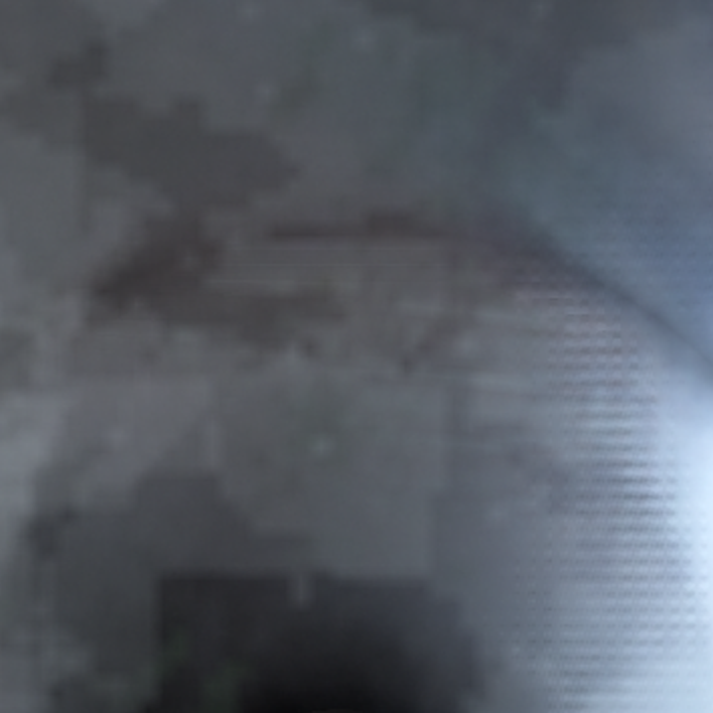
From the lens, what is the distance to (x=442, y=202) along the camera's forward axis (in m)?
0.089

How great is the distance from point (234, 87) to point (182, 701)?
46mm

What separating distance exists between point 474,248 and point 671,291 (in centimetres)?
1.7

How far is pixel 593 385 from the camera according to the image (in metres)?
0.091

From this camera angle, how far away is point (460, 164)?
0.089 m

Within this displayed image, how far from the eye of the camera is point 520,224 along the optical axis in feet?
0.297

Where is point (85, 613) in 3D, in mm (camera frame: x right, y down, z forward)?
(-20, 19, 89)

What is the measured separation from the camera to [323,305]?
0.285 feet

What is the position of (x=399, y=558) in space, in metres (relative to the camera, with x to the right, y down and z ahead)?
(0.003, 0.015, 0.091)

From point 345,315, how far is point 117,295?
0.017 metres

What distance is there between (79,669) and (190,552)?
1.2 cm

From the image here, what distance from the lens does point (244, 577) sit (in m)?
0.089

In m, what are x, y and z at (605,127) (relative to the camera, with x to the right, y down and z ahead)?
(0.019, -0.018, 0.091)

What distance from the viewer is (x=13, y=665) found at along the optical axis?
0.294ft

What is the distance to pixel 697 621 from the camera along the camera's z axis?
9.6 cm

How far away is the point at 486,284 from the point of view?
3.48 inches

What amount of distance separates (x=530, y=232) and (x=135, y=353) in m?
0.031

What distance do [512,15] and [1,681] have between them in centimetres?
6.3
